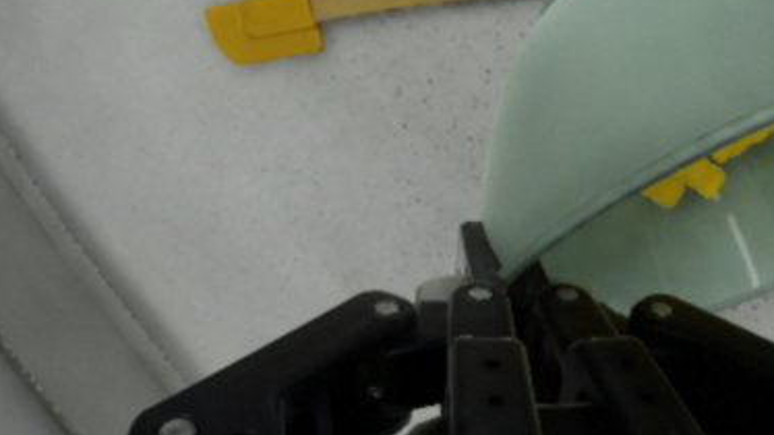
How far forward of the tool tip is the wooden-handled utensil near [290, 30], along the tool axis?
[A] 12 cm
[B] 19 cm
[B] 19 cm
Work out how much the end effector should move sideways and vertically to point at the wooden-handled utensil.
[A] right: 8 cm; up: 4 cm
[B] left: 8 cm; down: 4 cm
[C] left: 8 cm; up: 4 cm
[D] right: 8 cm; down: 4 cm
[C] left: 8 cm; up: 4 cm
